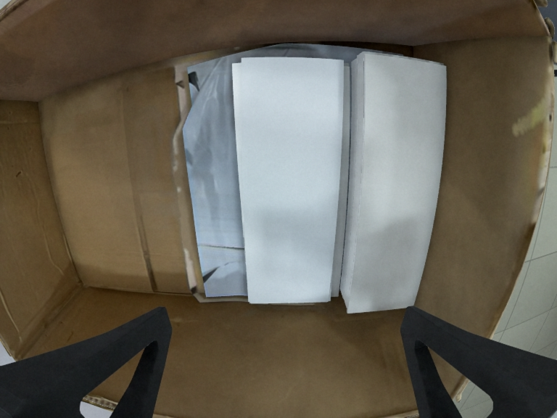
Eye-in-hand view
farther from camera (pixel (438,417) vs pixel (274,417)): pixel (274,417)
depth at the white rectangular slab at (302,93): 24.2 centimetres
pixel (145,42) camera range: 19.9 centimetres
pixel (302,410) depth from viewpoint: 22.3 centimetres
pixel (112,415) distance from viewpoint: 6.8 centimetres
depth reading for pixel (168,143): 29.1 centimetres
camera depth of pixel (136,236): 33.0 centimetres
